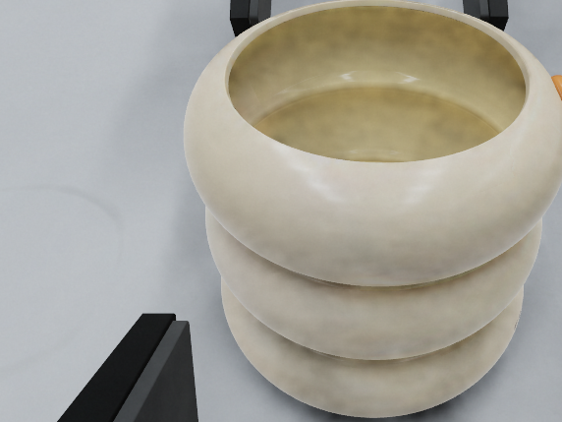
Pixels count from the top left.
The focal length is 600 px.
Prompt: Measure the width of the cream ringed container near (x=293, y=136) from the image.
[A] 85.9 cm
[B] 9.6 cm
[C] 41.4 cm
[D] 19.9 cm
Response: B

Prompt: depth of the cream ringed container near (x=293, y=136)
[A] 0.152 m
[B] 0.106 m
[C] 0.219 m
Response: C

